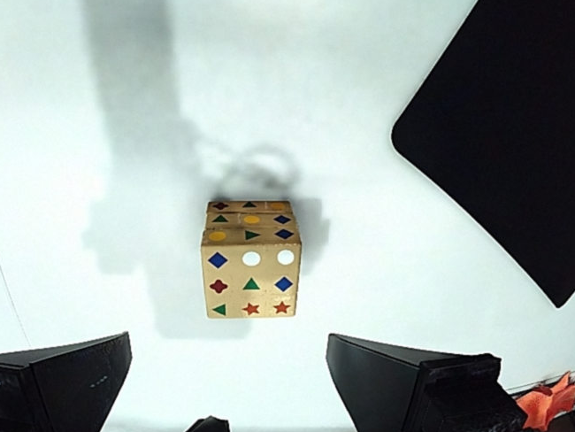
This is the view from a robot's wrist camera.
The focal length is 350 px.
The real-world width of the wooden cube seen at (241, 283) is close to 2 inches.
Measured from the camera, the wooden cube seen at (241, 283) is 8 inches away.
